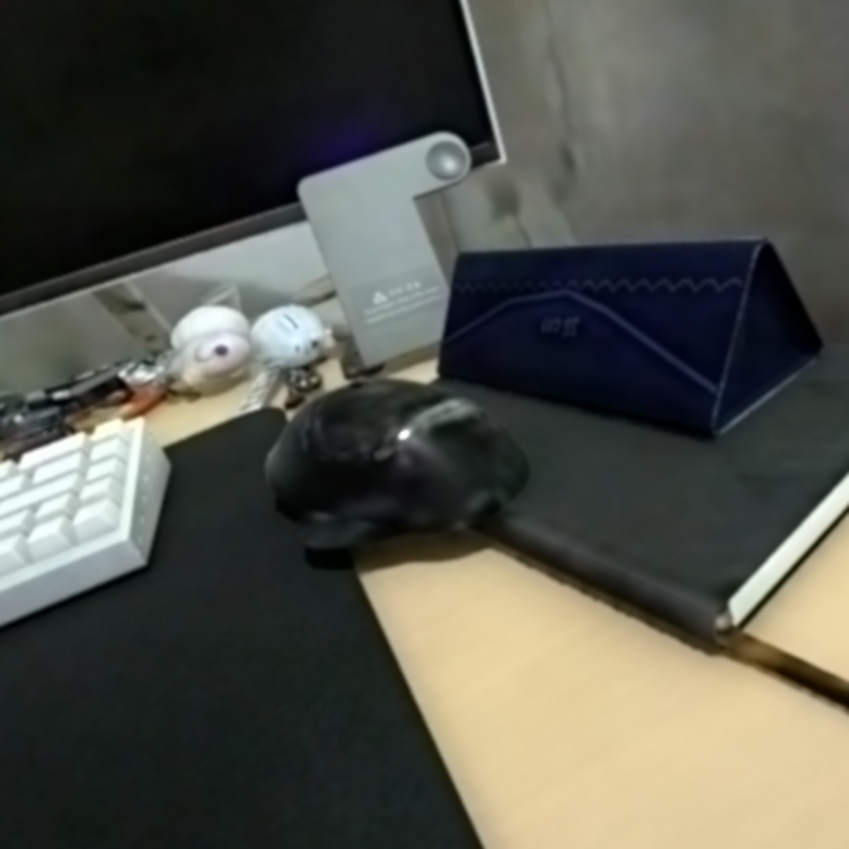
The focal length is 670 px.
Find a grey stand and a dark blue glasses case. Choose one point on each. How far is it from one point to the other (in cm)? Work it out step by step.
Grey stand: at (389, 266), depth: about 43.0 cm
Dark blue glasses case: at (667, 356), depth: about 23.8 cm
Offset in the image plane: about 14.8 cm
Depth offset = 43.0 - 23.8 = 19.2 cm
Total distance = sqrt(offset in the image plane^2 + depth offset^2) = sqrt(14.8^2 + 19.2^2) = 24.2 cm
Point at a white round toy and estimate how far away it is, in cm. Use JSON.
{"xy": [217, 332], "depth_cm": 51.5}
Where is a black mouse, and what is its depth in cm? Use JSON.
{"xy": [461, 477], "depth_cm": 22.2}
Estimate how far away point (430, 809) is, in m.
0.151
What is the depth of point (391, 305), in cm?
42.9
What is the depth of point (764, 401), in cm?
23.8
